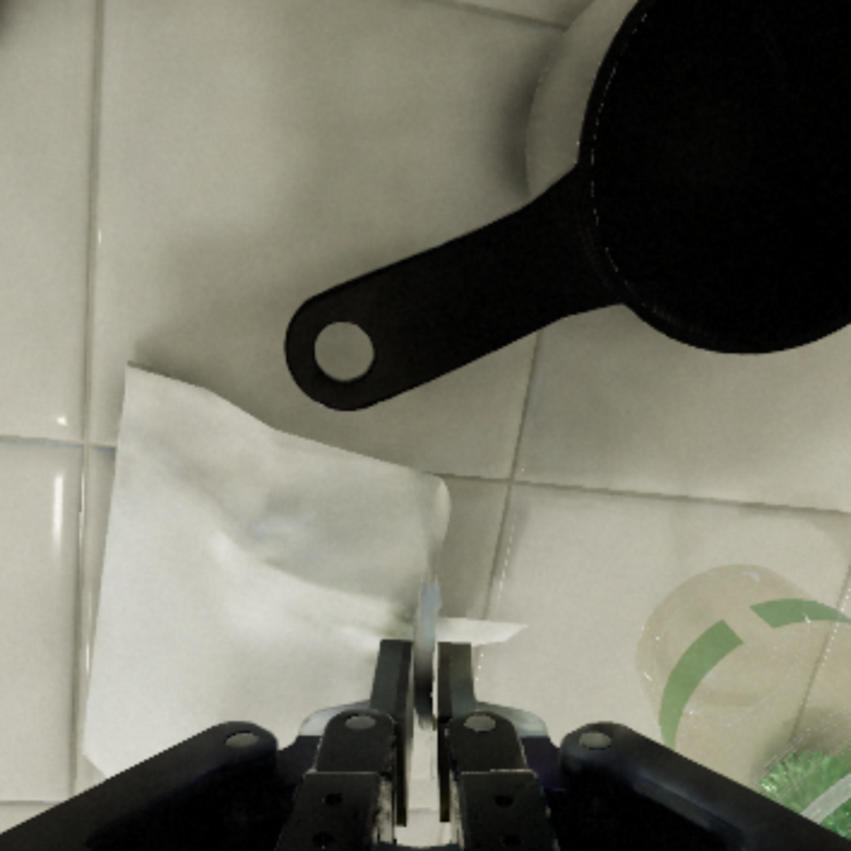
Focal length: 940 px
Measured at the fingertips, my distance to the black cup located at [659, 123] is 14.3 centimeters.
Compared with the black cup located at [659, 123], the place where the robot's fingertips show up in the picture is lower.
